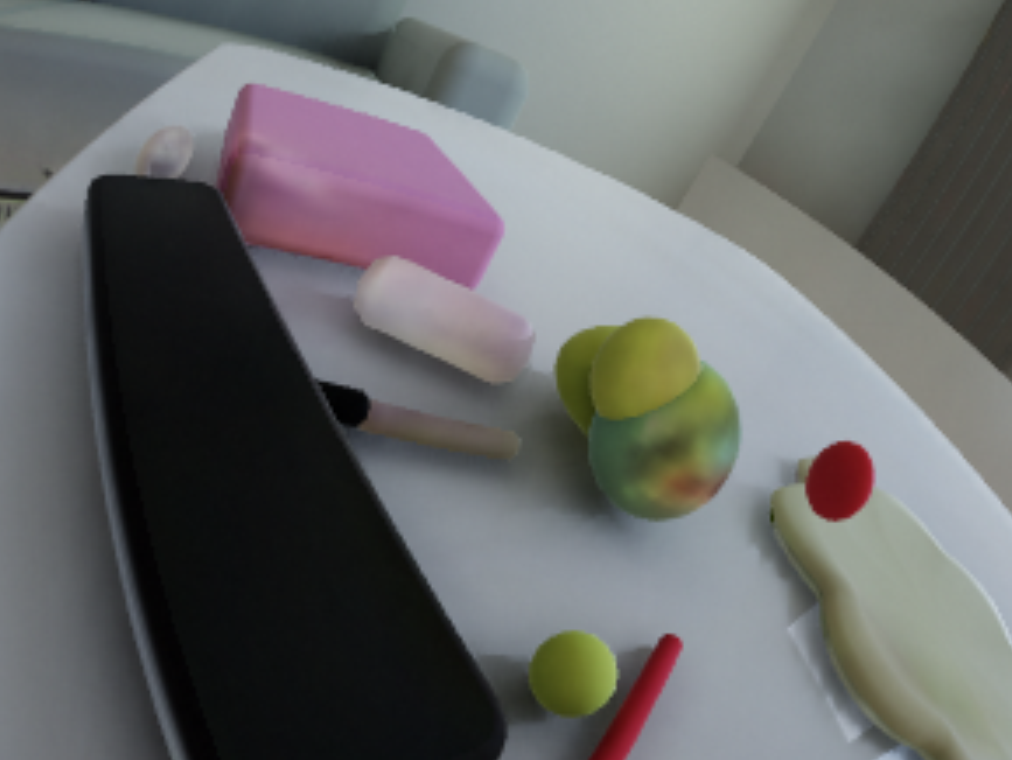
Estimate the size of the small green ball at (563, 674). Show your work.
Physical size ≈ 1.3 cm
Opposite edges: (528, 674), (616, 674)
Apparent size = 616 − 528 = 88 px
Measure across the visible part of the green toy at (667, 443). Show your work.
Physical size ≈ 4.4 cm
Opposite edges: (617, 325), (696, 511)
Apparent size = √((696 − 617)² + (511 − 325)²) = 202 px
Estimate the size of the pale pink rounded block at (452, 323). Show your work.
Physical size ≈ 4.8 cm
Opposite edges: (360, 280), (531, 360)
Apparent size = √((531 − 360)² + (360 − 280)²) = 189 px
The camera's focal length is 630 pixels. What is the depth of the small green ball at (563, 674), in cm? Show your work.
Depth = focal length × physical size ÷ apparent size = 630 × 1.3 ÷ 88 = 9.3 cm
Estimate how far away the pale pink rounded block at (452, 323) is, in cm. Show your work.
Depth = focal length × physical size ÷ apparent size = 630 × 4.8 ÷ 189 = 16.0 cm
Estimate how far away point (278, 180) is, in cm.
15.2
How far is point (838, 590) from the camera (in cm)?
15.3
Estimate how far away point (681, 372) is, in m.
0.123
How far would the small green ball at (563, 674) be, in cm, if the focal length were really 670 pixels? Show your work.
Depth = focal length × physical size ÷ apparent size = 670 × 1.3 ÷ 88 = 9.9 cm
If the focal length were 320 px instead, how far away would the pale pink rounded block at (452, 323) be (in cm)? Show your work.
Depth = focal length × physical size ÷ apparent size = 320 × 4.8 ÷ 189 = 8.1 cm
